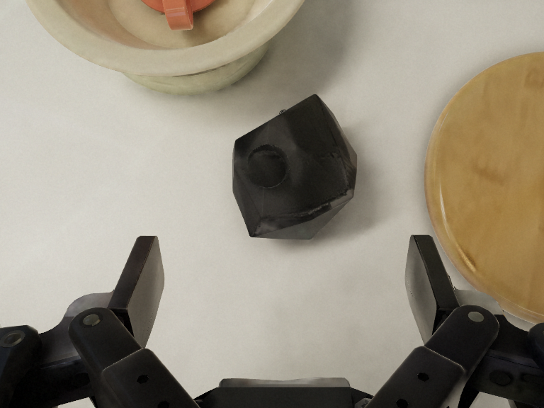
Operator: Judging from the image, how far is the black faceted block at column 314, row 167 from the surface at column 54, row 124? (in inches) A rough figure will do.
Robot: 7
Operator: Judging from the image, how far is the surface at column 117, row 285 from the surface at column 18, row 142? (in inches) A rough figure will do.
Robot: 8
Operator: Judging from the image, how far is the surface at column 335, row 324 from the surface at column 132, row 166? (in inches) A rough figure will do.
Robot: 6
Operator: Judging from the image, how far is the surface at column 172, row 13 from the surface at column 505, row 295? (in inches) A rough figure will do.
Robot: 9
Operator: is the black faceted block at column 314, row 167 further away than 21 inches from cam
Answer yes or no.
Robot: no
